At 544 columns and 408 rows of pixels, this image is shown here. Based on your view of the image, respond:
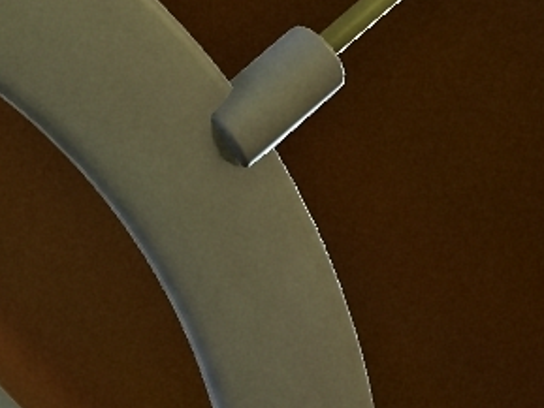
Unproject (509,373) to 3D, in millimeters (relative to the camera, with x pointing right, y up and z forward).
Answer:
(29, -21, 198)

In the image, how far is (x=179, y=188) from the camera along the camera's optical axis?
0.15 m

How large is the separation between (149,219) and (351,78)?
5.8 cm

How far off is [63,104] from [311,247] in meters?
0.03

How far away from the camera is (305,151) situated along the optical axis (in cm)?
20.1

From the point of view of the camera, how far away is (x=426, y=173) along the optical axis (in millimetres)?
198

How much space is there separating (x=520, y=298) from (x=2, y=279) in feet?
0.23

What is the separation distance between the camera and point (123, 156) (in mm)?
147

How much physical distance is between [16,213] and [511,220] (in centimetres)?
6.6

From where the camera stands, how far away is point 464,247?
0.649 ft

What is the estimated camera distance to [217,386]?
0.15m

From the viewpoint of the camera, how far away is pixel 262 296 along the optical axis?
154 mm

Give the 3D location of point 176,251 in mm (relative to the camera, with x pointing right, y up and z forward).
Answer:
(-9, -4, 150)

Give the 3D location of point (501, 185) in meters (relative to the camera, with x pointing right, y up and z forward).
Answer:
(0.028, 0.002, 0.196)

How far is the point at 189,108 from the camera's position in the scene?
0.489 ft

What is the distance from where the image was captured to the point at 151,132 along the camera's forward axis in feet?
0.48
